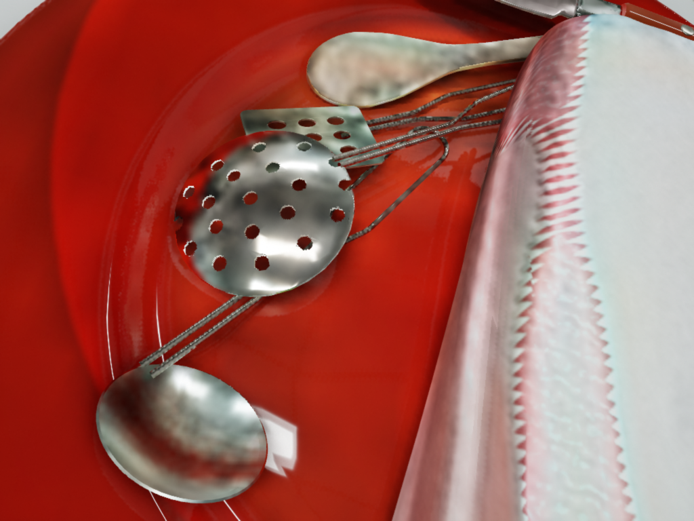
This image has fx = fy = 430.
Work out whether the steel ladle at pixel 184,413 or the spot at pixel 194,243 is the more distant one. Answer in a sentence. Between the steel ladle at pixel 184,413 and the spot at pixel 194,243, the more distant from the lens is the spot at pixel 194,243.
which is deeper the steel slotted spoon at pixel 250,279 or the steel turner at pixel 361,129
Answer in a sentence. Between the steel slotted spoon at pixel 250,279 and the steel turner at pixel 361,129, the one lying at greater depth is the steel turner.
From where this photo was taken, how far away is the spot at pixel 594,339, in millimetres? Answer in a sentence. The distance between the lens and the spot at pixel 594,339 is 86mm.
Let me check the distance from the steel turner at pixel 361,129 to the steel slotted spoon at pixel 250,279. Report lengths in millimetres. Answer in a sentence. The steel slotted spoon at pixel 250,279 lies at a distance from the steel turner at pixel 361,129 of about 60mm.
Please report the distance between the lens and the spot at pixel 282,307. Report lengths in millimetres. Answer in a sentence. Relative to the camera, the spot at pixel 282,307 sits at a depth of 109mm.
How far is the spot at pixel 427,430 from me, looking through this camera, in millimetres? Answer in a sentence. As far as I can tell, the spot at pixel 427,430 is 93mm from the camera.
